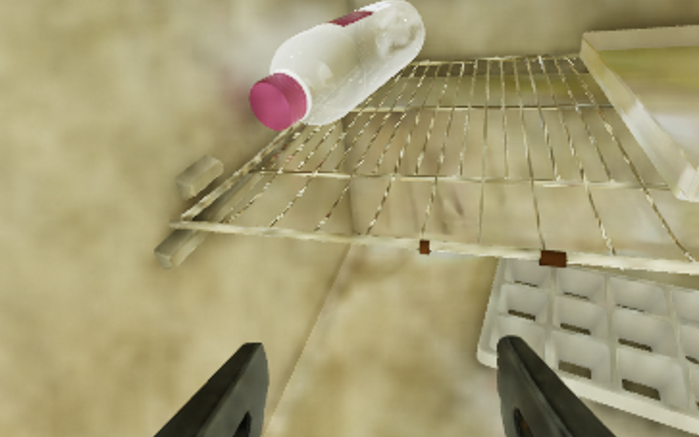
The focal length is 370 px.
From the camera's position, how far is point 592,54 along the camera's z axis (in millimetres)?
251

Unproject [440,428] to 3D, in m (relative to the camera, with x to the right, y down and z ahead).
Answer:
(0.064, 0.135, 0.260)

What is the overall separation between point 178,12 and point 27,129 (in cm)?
8.4

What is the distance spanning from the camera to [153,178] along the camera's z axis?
0.17m

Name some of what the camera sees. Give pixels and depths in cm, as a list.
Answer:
- bottle [324, 52]: 21.2 cm

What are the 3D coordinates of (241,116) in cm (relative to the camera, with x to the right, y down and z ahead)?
(-6.0, -6.3, 21.9)

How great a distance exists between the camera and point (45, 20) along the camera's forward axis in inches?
4.85

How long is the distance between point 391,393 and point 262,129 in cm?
20.7

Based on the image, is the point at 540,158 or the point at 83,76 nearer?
the point at 83,76

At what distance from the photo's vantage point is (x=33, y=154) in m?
0.13

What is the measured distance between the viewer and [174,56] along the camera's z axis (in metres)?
0.17

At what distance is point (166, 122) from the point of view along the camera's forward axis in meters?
0.17

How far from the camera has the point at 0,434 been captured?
0.13 metres

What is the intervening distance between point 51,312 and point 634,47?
1.305 feet

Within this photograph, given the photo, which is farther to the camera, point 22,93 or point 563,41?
point 563,41

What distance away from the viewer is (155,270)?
0.583 ft

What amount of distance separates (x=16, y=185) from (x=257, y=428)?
10.5cm

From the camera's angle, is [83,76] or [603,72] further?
[603,72]
